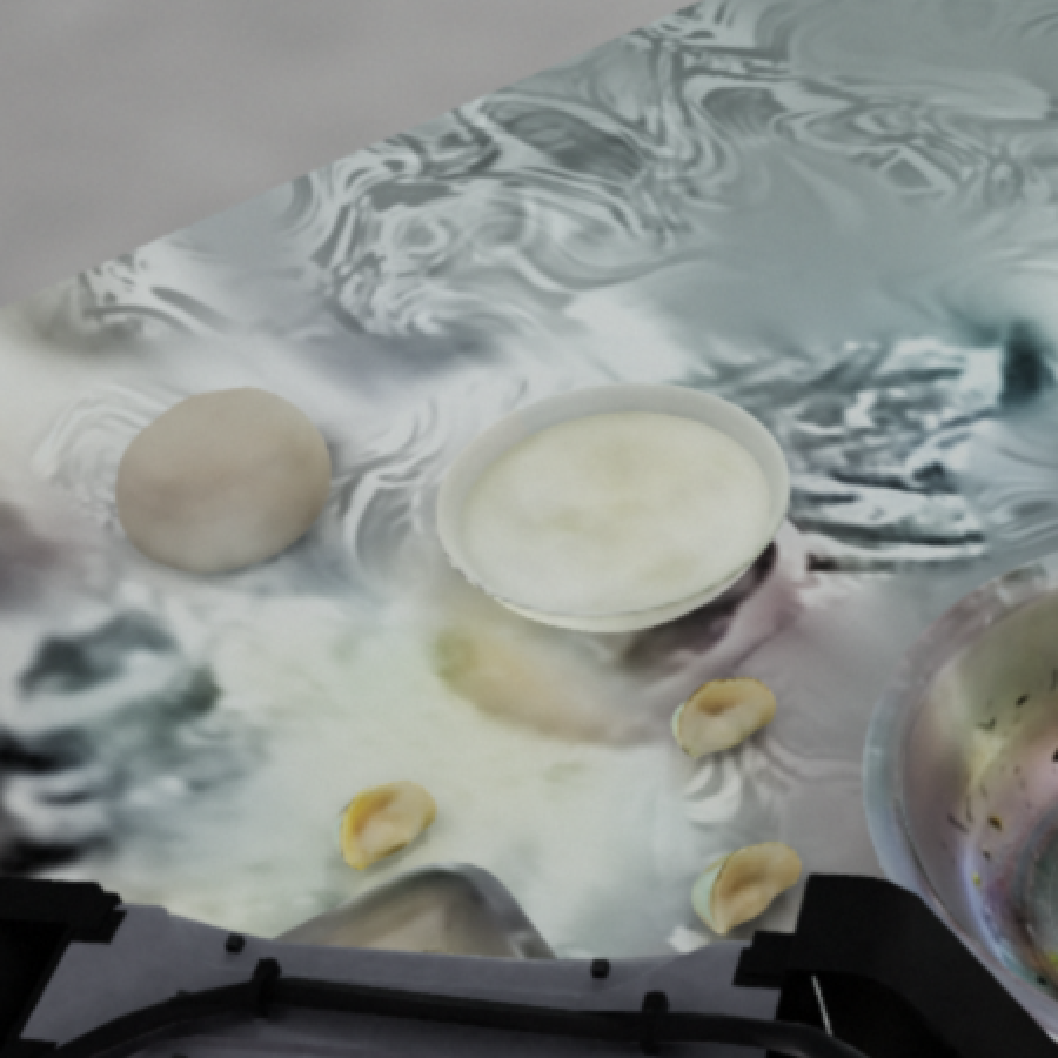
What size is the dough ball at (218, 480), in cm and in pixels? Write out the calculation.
Real size ≈ 11.8 cm
Edge pixels: (124, 528), (319, 431)
Apparent size = √((319 - 124)² + (528 - 431)²) = 218 px
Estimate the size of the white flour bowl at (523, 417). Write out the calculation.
Real size ≈ 18.1 cm
Edge pixels: (434, 506), (787, 506)
Apparent size = 787 - 434 = 353 px
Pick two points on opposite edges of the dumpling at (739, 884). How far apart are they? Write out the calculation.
Real size ≈ 5.0 cm
Edge pixels: (698, 916), (789, 848)
Apparent size = √((789 - 698)² + (916 - 848)²) = 114 px
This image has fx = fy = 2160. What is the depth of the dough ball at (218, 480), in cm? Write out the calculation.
Depth = focal length × real size / apparent size = 2160 × 11.8 / 218 = 116.9 cm
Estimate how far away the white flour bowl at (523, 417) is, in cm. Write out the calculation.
Depth = focal length × real size / apparent size = 2160 × 18.1 / 353 = 110.8 cm
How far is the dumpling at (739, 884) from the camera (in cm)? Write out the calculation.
Depth = focal length × real size / apparent size = 2160 × 5.0 / 114 = 94.7 cm
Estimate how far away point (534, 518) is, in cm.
111.3
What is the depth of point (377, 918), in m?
0.911
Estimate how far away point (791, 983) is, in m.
0.464
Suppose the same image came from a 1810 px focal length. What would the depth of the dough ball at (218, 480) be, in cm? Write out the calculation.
Depth = focal length × real size / apparent size = 1810 × 11.8 / 218 = 98.0 cm
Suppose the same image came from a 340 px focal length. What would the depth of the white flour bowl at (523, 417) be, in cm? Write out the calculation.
Depth = focal length × real size / apparent size = 340 × 18.1 / 353 = 17.4 cm
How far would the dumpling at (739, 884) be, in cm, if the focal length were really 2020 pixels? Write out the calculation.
Depth = focal length × real size / apparent size = 2020 × 5.0 / 114 = 88.6 cm
